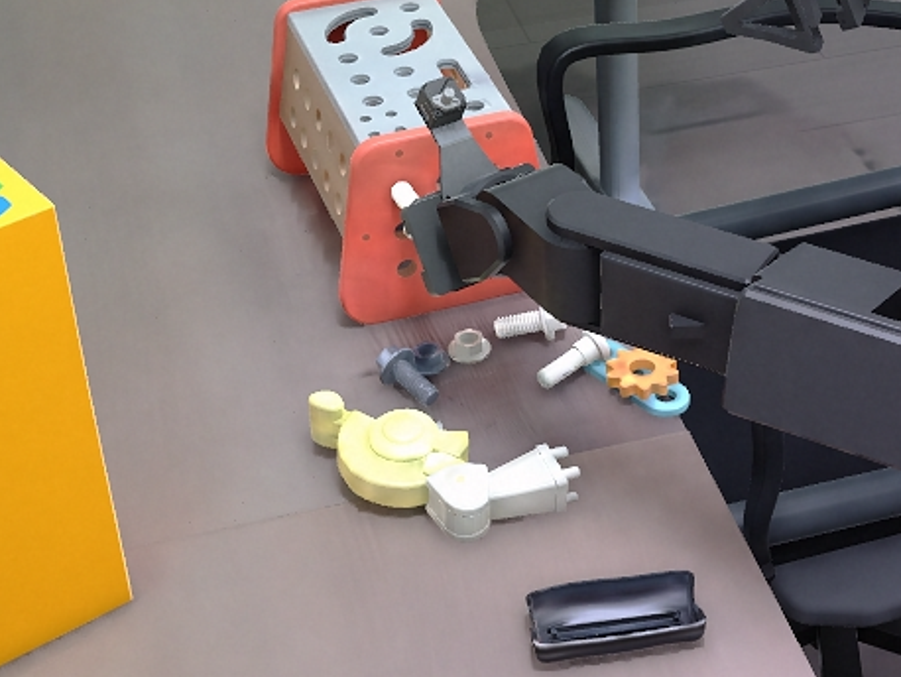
(1) which one closer to camera, the white hex head bolt at pixel (518, 323) or the small black case at pixel (573, 630)?
Solution: The small black case.
(2) Before I go further, how long is the small black case at pixel (573, 630), in metres? Roughly is fine.
Solution: Approx. 0.1 m.
(3) Give me the depth of the grey bolt at pixel (400, 367). Use metres. Roughly is fine.
Solution: Approx. 1.5 m.
(4) What's the z-distance of the white peg at pixel (597, 343) from the camera, in metres? Roughly is fine.
Solution: Approx. 1.5 m.
